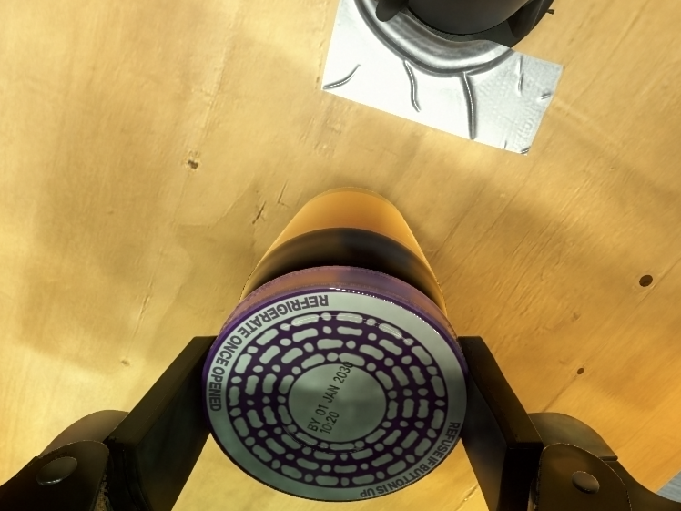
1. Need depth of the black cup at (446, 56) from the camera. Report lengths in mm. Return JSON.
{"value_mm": 172}
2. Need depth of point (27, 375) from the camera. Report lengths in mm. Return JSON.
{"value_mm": 271}
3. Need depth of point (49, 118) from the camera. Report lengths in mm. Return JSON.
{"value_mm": 205}
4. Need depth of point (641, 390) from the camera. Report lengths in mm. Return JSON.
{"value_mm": 242}
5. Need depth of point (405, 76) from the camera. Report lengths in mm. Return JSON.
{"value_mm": 183}
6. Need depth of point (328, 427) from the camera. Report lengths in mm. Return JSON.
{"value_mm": 86}
